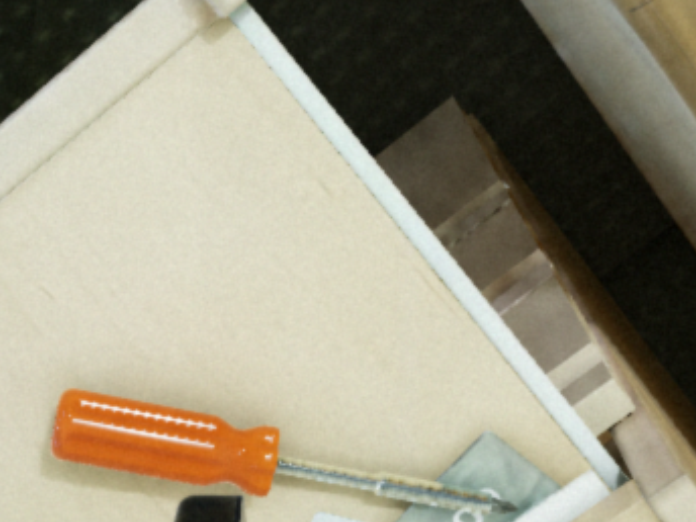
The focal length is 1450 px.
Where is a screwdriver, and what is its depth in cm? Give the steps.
Pixel: (233, 452)
Edge pixels: (54, 422), (515, 506)
Apparent size = sqrt((515 - 54)^2 + (506 - 422)^2) = 469 px
Real size: about 18.7 cm
Depth = focal length * real size / apparent size = 1450 * 18.7 / 469 = 57.8 cm
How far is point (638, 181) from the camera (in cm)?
125.2
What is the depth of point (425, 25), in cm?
118.6
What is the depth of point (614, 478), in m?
0.601
